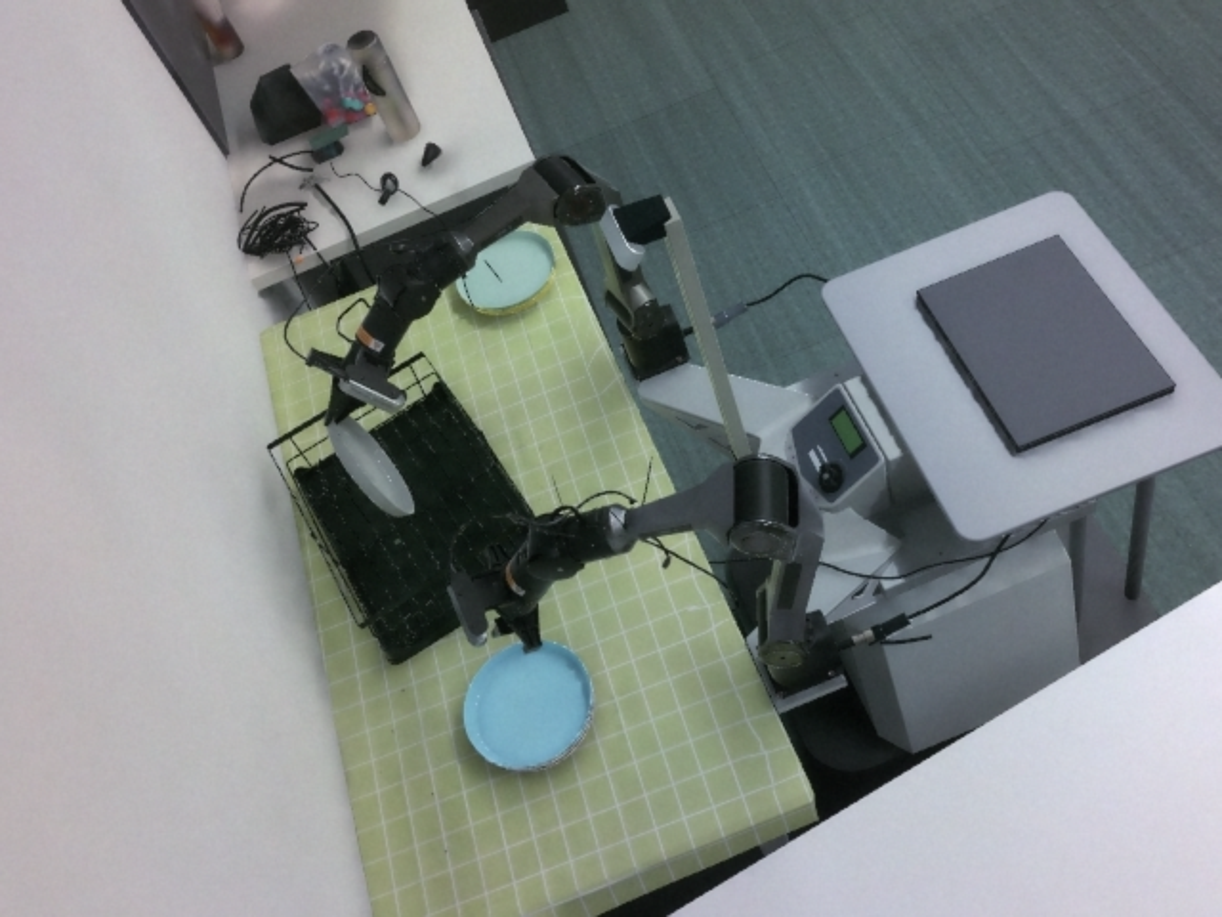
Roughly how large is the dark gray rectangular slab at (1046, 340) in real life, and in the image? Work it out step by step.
Physical span ≈ 23.9 cm
Opposite edges: (974, 387), (1109, 300)
Span in the image = √((1109 - 974)² + (387 - 300)²) = 161 px
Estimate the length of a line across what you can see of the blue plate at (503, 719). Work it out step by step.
Physical span ≈ 18.2 cm
Opposite edges: (464, 703), (591, 703)
Span in the image = 591 - 464 = 127 px
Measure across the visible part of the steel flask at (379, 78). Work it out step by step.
Physical span ≈ 23.1 cm
Opposite edges: (357, 32), (410, 139)
Span in the image = √((410 - 357)² + (139 - 32)²) = 119 px
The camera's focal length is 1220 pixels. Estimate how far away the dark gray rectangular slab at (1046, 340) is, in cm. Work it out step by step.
Depth = focal length · physical span / span in the image = 1220 · 23.9 / 161 = 181.1 cm
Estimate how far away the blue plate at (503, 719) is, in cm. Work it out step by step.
Depth = focal length · physical span / span in the image = 1220 · 18.2 / 127 = 174.8 cm
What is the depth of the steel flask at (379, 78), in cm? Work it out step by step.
Depth = focal length · physical span / span in the image = 1220 · 23.1 / 119 = 236.8 cm
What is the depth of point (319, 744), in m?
1.669
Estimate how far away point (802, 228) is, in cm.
309.8
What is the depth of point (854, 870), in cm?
147.7
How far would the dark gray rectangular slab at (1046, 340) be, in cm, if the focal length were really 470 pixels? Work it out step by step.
Depth = focal length · physical span / span in the image = 470 · 23.9 / 161 = 69.8 cm
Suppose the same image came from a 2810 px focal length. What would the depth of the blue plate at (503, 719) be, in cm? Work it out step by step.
Depth = focal length · physical span / span in the image = 2810 · 18.2 / 127 = 402.7 cm
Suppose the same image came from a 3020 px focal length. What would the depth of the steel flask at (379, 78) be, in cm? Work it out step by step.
Depth = focal length · physical span / span in the image = 3020 · 23.1 / 119 = 586.2 cm
